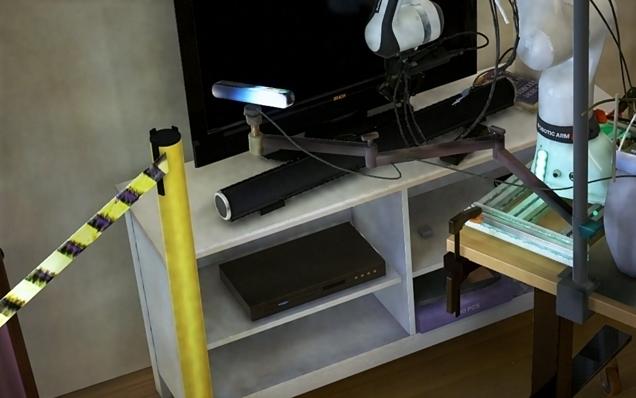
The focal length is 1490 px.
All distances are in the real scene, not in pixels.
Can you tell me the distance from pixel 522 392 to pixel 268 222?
860 mm

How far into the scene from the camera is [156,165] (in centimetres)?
289.6

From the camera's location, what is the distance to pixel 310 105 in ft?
11.663

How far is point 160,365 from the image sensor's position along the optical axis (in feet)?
12.289

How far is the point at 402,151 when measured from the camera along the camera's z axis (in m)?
2.940

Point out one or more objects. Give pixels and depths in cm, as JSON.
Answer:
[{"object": "black soundbar", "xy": [293, 182], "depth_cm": 339.1}, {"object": "post", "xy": [185, 300], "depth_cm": 311.6}, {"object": "black media box", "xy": [259, 287], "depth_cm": 357.0}]

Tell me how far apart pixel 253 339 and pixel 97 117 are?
705 millimetres

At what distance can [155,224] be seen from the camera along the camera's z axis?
339.0 cm

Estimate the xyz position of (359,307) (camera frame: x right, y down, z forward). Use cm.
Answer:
(10.7, 28.1, 385.8)

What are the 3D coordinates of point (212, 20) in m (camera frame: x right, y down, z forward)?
(-0.235, -0.398, 3.311)

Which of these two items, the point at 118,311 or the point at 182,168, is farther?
the point at 118,311

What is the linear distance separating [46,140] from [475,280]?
3.741 ft

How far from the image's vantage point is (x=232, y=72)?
340.7 cm

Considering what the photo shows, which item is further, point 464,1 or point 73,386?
point 73,386

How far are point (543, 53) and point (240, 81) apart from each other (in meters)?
0.837

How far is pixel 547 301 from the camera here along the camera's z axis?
3335 millimetres

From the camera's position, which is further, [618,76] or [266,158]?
[618,76]

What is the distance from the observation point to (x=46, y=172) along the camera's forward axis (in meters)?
3.542
